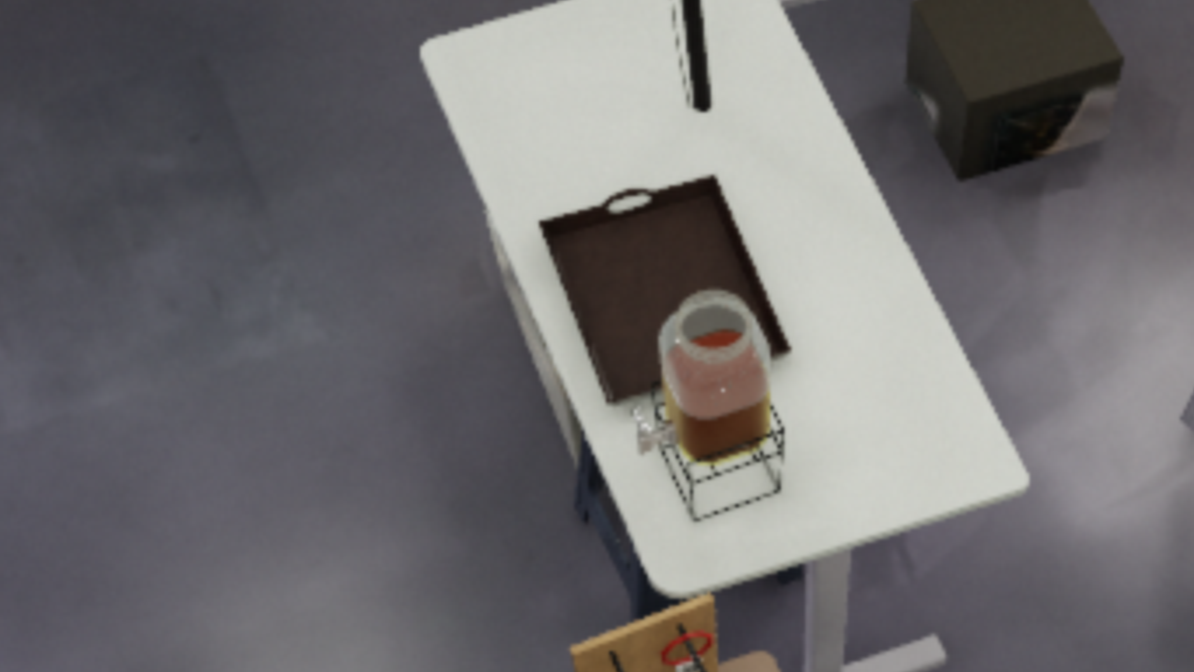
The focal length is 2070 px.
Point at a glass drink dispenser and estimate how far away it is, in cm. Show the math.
Position in the image: (733, 383)
Edge pixels: (661, 378), (770, 378)
Span in the image = 770 - 661 = 109 px
Real span ≈ 14.5 cm
Distance = focal length × real span / span in the image = 2070 × 14.5 / 109 = 275.4 cm
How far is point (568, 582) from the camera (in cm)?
391.4
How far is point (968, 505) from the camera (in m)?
2.988
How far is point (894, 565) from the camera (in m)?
3.960
